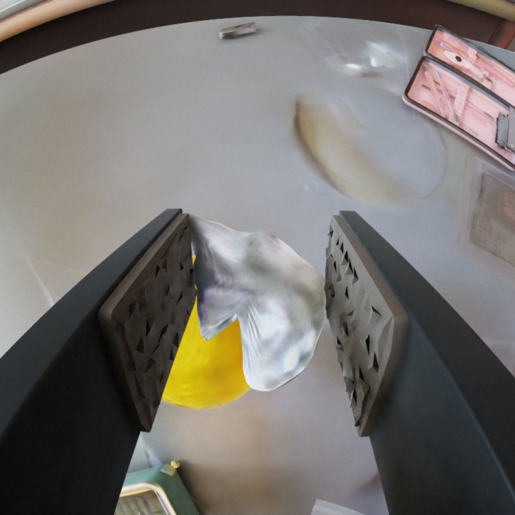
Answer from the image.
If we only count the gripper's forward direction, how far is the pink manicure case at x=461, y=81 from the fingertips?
294 mm.
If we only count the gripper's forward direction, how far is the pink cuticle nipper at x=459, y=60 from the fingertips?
316 mm.
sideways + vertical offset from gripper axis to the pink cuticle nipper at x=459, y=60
246 mm right, 138 mm up.
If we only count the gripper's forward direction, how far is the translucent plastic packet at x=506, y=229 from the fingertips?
166 mm.
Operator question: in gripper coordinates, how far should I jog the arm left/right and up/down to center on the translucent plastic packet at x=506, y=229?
227 mm right, 44 mm down.
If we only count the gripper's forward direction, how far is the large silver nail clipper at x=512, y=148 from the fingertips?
220 mm.
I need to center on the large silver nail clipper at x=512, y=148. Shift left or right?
Right.
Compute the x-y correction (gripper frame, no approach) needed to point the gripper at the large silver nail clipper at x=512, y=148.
265 mm right, 32 mm up.
